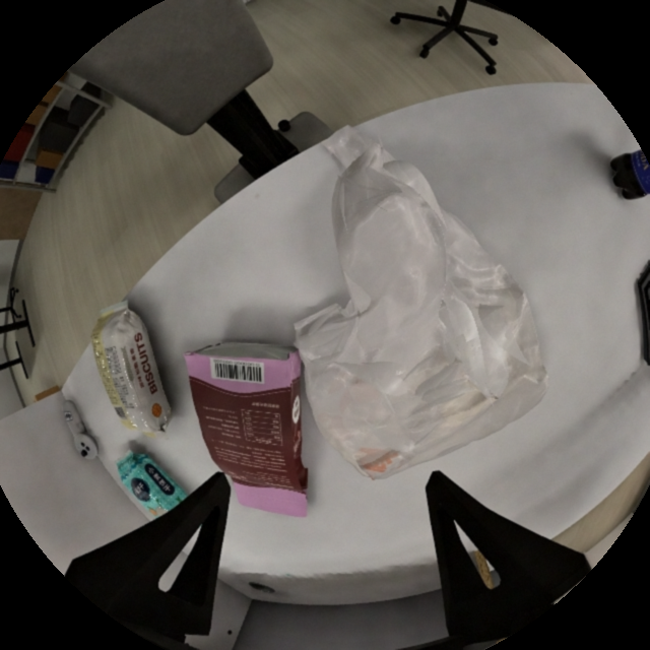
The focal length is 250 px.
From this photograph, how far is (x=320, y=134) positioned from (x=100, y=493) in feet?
3.820

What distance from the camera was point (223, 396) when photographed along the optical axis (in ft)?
0.601

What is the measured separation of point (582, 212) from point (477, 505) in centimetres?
30.3

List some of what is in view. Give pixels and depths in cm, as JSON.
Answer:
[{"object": "beige snack packet", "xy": [131, 364], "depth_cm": 20.2}, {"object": "white game controller", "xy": [76, 426], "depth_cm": 29.3}, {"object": "teal snack packet", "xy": [159, 502], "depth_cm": 23.5}, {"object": "white plastic bag", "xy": [405, 380], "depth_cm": 17.2}]

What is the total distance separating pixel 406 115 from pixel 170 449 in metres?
0.479

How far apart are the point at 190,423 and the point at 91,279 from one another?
1.717 meters

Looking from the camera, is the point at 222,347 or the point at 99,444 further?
the point at 99,444

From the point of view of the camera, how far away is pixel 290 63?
74.5 centimetres

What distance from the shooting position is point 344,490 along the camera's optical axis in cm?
24.1

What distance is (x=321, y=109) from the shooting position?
79.6 cm

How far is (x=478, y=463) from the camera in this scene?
213 millimetres

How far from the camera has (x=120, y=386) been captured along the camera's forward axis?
19.6cm

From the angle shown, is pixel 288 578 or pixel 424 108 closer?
pixel 424 108

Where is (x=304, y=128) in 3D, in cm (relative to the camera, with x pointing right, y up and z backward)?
(-7.0, 66.5, -66.0)

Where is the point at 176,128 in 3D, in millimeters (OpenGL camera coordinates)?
(-190, 252, -208)

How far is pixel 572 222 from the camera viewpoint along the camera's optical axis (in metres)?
0.151

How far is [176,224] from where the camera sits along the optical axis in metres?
0.984

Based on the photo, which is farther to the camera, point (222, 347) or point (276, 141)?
point (276, 141)
